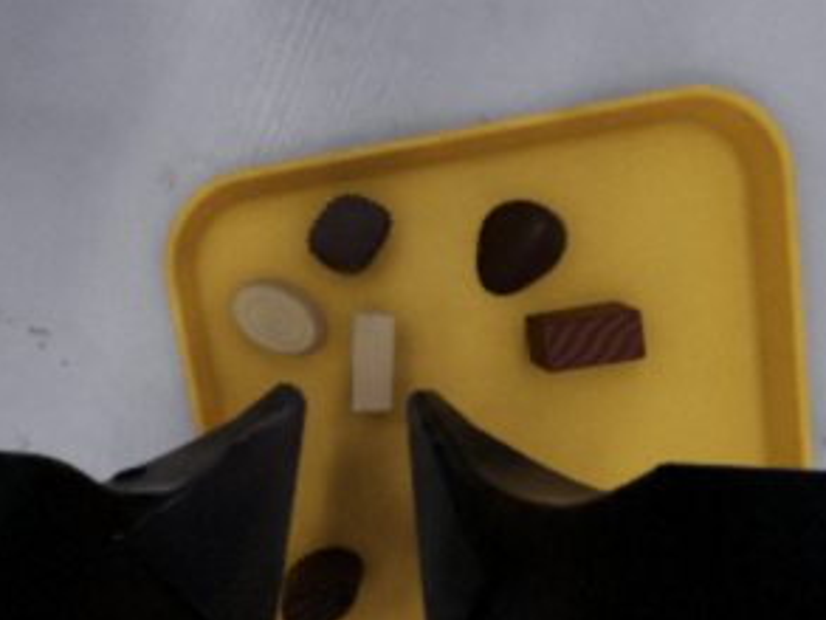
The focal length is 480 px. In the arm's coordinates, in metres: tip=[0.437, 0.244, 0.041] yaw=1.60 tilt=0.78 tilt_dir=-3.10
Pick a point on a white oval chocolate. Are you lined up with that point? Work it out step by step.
White oval chocolate: pixel (303, 331)
Where the gripper would land if lowered vertically: (358, 369)
Gap right in the image ≈ -0.021 m
Gap up in the image ≈ 0.013 m
Image right, in the arm's axes = (cos(yaw), sin(yaw)) = (cos(1.60), sin(1.60)) = (-0.029, 1.000)
Image up, in the arm's axes = (-sin(yaw), cos(yaw)) = (-1.000, -0.029)
Move = gap right · image right + gap up · image up = -0.021 · (-0.029, 1.000) + 0.013 · (-1.000, -0.029) = (-0.012, -0.021) m
New position = tip + move = (0.437, 0.244) + (-0.012, -0.021) = (0.425, 0.223) m
Length of the move = √((-0.012)² + (-0.021)²) = 0.024 m
Lined up (within 0.02 m)? 0.024 ≥ 0.02, so no
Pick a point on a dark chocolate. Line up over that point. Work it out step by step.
Dark chocolate: pixel (336, 235)
Where the gripper would land if lowered vertically: (358, 369)
Gap right in the image ≈ -0.009 m
Gap up in the image ≈ 0.047 m
Image right, in the arm's axes = (cos(yaw), sin(yaw)) = (cos(1.60), sin(1.60)) = (-0.029, 1.000)
Image up, in the arm's axes = (-sin(yaw), cos(yaw)) = (-1.000, -0.029)
Move = gap right · image right + gap up · image up = -0.009 · (-0.029, 1.000) + 0.047 · (-1.000, -0.029) = (-0.047, -0.010) m
New position = tip + move = (0.437, 0.244) + (-0.047, -0.010) = (0.390, 0.234) m
Length of the move = √((-0.047)² + (-0.010)²) = 0.048 m
Lined up before moving (within 0.02 m)? 0.048 ≥ 0.02, so no
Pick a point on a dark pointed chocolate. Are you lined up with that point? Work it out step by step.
Dark pointed chocolate: pixel (511, 266)
Where the gripper would land if lowered vertically: (358, 369)
Gap right in the image ≈ 0.054 m
Gap up in the image ≈ 0.037 m
Image right, in the arm's axes = (cos(yaw), sin(yaw)) = (cos(1.60), sin(1.60)) = (-0.029, 1.000)
Image up, in the arm's axes = (-sin(yaw), cos(yaw)) = (-1.000, -0.029)
Move = gap right · image right + gap up · image up = 0.054 · (-0.029, 1.000) + 0.037 · (-1.000, -0.029) = (-0.039, 0.053) m
New position = tip + move = (0.437, 0.244) + (-0.039, 0.053) = (0.398, 0.297) m
Length of the move = √((-0.039)² + 0.053²) = 0.066 m
Lined up (within 0.02 m)? 0.066 ≥ 0.02, so no
